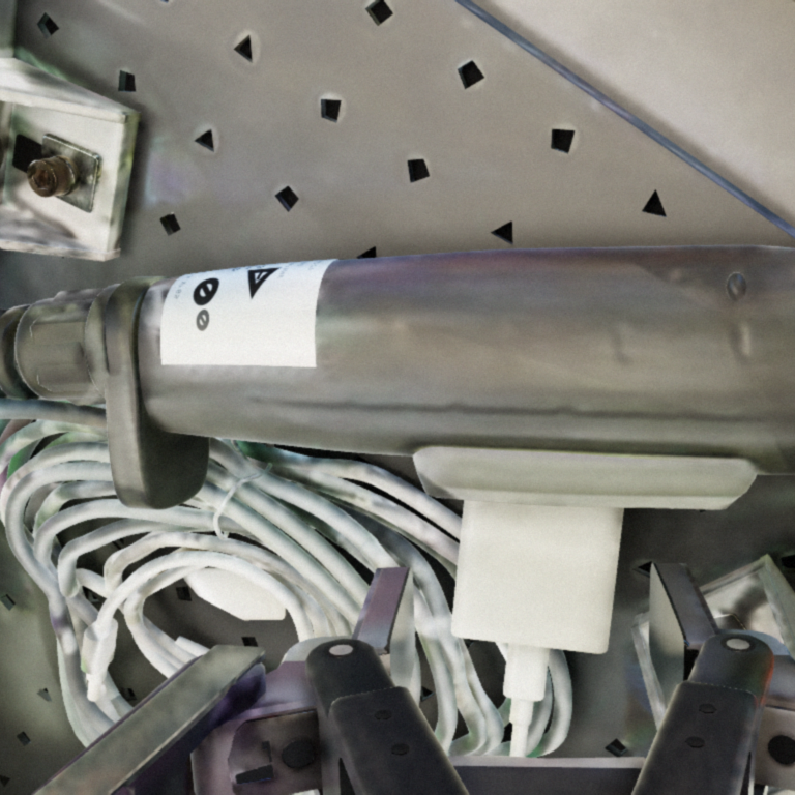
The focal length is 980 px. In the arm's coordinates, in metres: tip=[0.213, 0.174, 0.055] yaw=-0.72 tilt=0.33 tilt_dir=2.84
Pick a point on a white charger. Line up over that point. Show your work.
White charger: pixel (564, 557)
Where the gripper would land: (547, 578)
Gap right in the image ≈ 0.003 m
Gap up in the image ≈ 0.005 m
Image right, in the arm's axes = (cos(yaw), sin(yaw)) = (cos(-0.72), sin(-0.72)) = (0.752, -0.659)
Image up, in the arm's axes = (-sin(yaw), cos(yaw)) = (0.659, 0.752)
Move = gap right × image right + gap up × image up = 0.003 × (0.752, -0.659) + 0.005 × (0.659, 0.752) = (0.006, 0.002) m
Target = tip + move = (0.213, 0.174) + (0.006, 0.002) = (0.219, 0.176) m
Length of the move = √(0.006² + 0.002²) = 0.006 m
Lined up before the move (within 0.02 m)? 0.006 < 0.02, so yes
